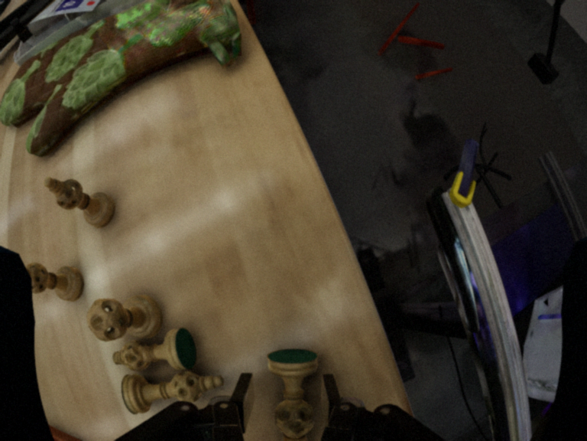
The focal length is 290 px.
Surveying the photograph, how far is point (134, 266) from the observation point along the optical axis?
0.18 metres

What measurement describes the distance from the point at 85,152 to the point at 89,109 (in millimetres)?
45

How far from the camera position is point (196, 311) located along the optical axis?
179mm

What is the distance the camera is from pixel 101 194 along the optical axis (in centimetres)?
18.9

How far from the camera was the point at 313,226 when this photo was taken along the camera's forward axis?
0.650ft

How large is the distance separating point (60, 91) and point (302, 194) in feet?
0.88

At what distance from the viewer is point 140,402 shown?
0.454 feet

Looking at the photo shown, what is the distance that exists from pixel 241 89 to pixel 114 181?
0.13 meters

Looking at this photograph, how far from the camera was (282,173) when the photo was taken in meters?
0.21

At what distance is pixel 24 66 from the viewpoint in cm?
20.2

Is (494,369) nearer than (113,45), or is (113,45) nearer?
(113,45)

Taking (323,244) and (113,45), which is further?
(113,45)

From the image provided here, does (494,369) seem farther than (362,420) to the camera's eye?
Yes

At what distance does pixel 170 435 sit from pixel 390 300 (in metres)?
1.09

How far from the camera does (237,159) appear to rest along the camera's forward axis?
0.21 metres

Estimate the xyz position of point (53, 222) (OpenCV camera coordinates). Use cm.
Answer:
(-21.4, 0.2, 19.1)

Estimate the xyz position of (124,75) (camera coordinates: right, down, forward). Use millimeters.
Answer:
(-156, -133, 207)
